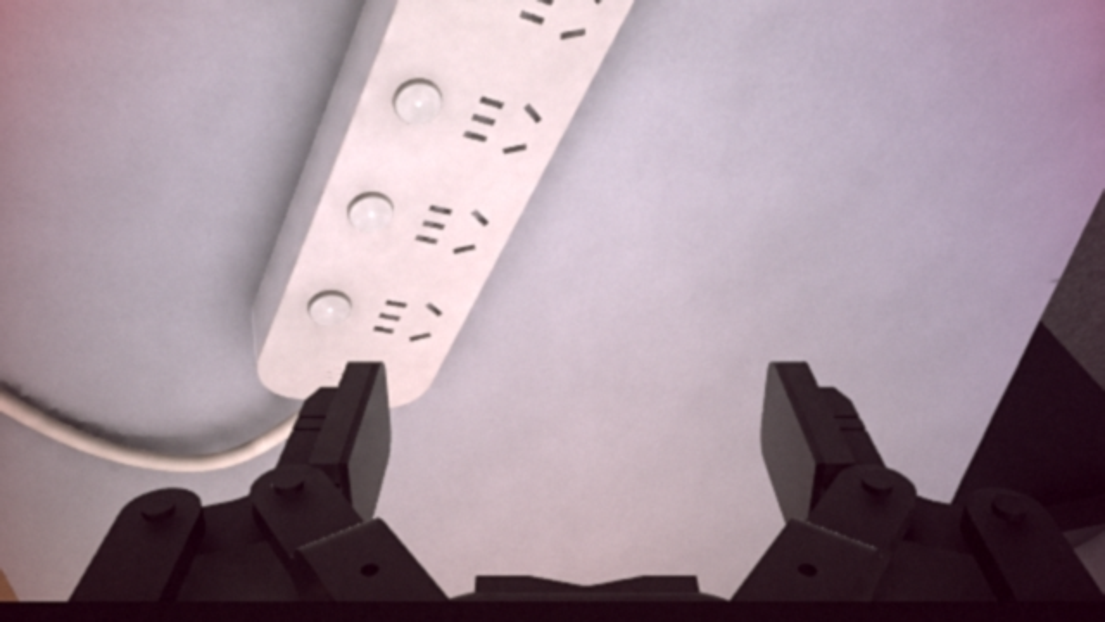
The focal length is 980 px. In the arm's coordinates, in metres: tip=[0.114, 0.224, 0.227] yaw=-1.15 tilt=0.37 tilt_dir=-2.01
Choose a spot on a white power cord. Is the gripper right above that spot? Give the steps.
White power cord: at (66, 434)
Spot straight below the gripper: (460, 79)
Offset right in the picture ≈ -0.160 m
Offset up in the picture ≈ -0.147 m
Picture right, in the arm's axes = (cos(yaw), sin(yaw)) = (cos(-1.15), sin(-1.15)) = (0.408, -0.913)
Picture up, in the arm's axes = (-sin(yaw), cos(yaw)) = (0.913, 0.408)
Move = offset right × picture right + offset up × picture up = -0.160 × (0.408, -0.913) + (-0.147) × (0.913, 0.408) = (-0.199, 0.086) m
New position = tip + move = (0.114, 0.224) + (-0.199, 0.086) = (-0.085, 0.310) m
Length of the move = √((-0.199)² + 0.086²) = 0.217 m
Lined up (within 0.02 m)? 0.217 ≥ 0.02, so no
